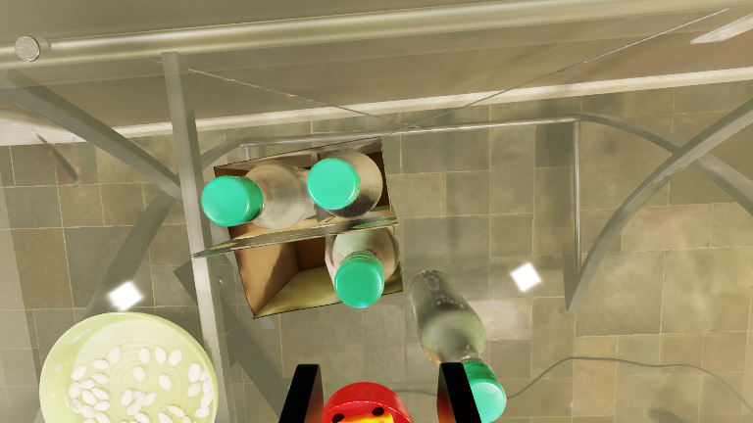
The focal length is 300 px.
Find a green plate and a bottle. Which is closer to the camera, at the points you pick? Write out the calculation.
Green plate: pixel (114, 327), depth ≈ 32.6 cm
Bottle: pixel (458, 343), depth ≈ 19.4 cm
Compare the depths: 19.4 < 32.6
Closer to the camera: bottle
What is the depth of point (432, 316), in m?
0.22
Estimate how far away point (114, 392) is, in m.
0.33
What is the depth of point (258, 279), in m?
0.23
